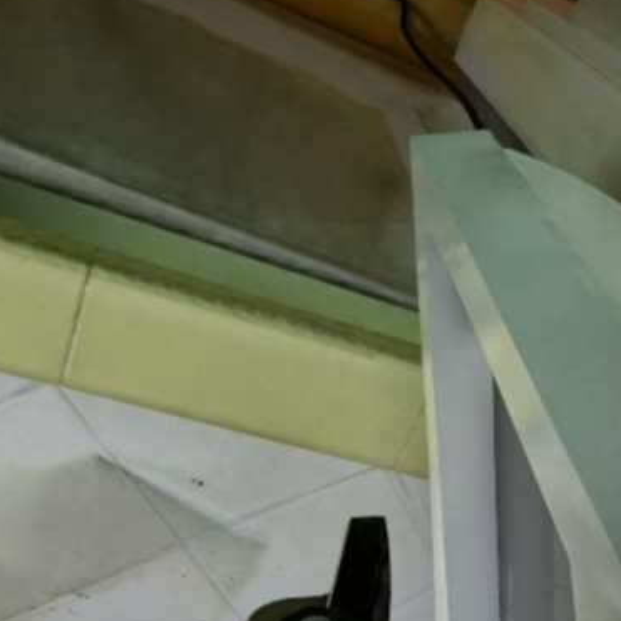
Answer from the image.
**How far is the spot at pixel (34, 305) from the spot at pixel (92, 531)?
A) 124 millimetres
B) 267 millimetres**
A

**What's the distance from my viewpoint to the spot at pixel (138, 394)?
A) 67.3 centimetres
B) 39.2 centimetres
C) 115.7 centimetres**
B

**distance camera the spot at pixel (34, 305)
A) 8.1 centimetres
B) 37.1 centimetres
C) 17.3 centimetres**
B

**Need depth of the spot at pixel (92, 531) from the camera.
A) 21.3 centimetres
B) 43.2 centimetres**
B

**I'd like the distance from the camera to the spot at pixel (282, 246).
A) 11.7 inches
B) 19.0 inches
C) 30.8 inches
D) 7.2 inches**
B

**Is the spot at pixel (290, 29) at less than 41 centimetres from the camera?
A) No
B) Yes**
A

